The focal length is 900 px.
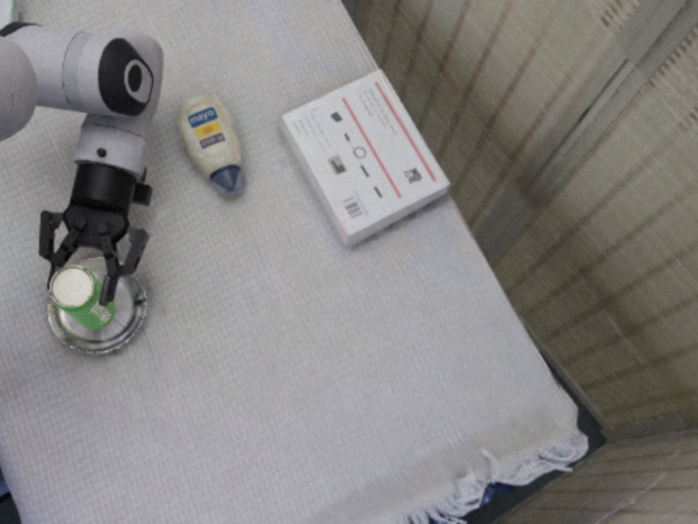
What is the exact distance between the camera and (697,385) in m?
1.464

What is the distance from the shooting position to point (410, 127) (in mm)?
1284

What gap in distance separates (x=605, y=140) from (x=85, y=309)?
0.724 metres

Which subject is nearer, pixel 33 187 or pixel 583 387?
pixel 33 187

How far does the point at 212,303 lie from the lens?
4.113ft

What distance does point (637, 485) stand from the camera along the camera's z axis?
4.658 ft

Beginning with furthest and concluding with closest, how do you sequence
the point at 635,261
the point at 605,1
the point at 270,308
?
the point at 635,261 > the point at 270,308 > the point at 605,1

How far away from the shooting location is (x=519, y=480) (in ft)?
3.998

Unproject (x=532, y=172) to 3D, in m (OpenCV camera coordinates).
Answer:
(0.297, -0.146, 1.477)

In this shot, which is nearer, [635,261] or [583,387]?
[635,261]

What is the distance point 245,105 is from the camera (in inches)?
52.23

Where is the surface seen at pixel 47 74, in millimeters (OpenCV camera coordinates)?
(-349, -218, 1039)

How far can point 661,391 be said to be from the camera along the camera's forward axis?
1.587m

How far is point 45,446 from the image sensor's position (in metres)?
1.193

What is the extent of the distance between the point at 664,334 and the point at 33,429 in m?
0.964

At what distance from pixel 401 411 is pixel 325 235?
0.269 meters

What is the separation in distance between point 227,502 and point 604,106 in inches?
28.22
